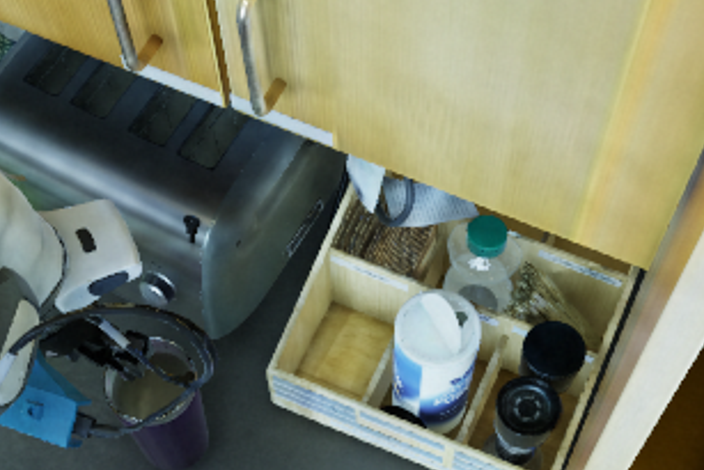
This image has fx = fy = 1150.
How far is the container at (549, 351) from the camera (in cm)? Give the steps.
Actual span: about 5.7 cm
Edge pixels: (525, 338), (579, 369)
Span in the image = sqrt((579 - 525)^2 + (369 - 338)^2) = 62 px
Distance = focal length * actual span / span in the image = 1150 * 5.7 / 62 = 105.7 cm
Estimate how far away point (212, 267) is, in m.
1.08
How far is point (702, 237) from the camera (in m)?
0.37
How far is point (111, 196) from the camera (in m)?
1.07
